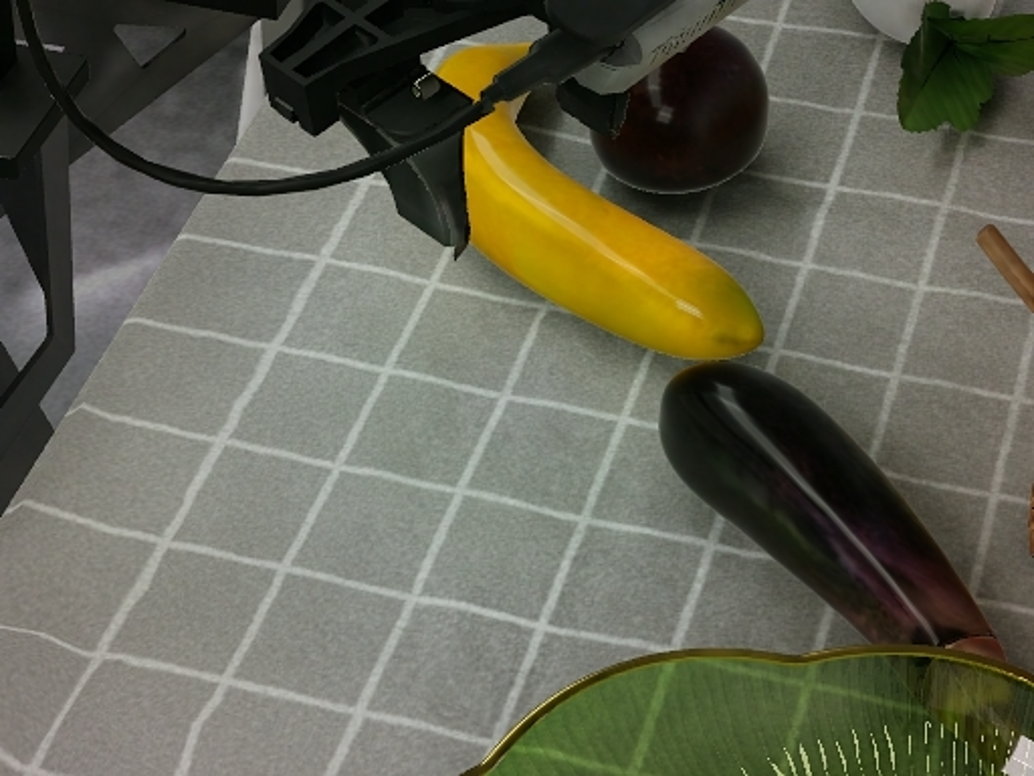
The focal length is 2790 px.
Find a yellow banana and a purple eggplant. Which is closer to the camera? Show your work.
Yellow banana: pixel (610, 277), depth ~ 88.7 cm
Purple eggplant: pixel (883, 578), depth ~ 77.3 cm
Comparison: 77.3 < 88.7
Closer: purple eggplant
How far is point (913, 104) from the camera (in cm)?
98.1
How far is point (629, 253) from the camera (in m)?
0.886
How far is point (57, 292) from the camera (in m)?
1.135
